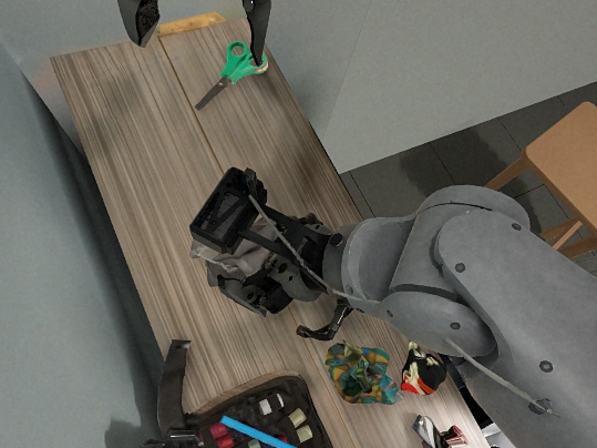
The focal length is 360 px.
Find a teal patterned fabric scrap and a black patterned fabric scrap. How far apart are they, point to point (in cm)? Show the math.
Teal patterned fabric scrap: at (368, 370), depth ≈ 39.9 cm
Black patterned fabric scrap: at (424, 370), depth ≈ 39.4 cm
Gap across the image ≈ 6.2 cm
Depth gap = 39.9 - 39.4 = 0.5 cm
Distance = √(gap across the image² + depth gap²) = √(6.2² + 0.5²) = 6.2 cm
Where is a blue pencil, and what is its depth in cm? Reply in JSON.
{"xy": [238, 425], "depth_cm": 35.5}
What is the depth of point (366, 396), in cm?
40.5
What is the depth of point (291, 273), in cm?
33.3
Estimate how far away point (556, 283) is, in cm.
18.4
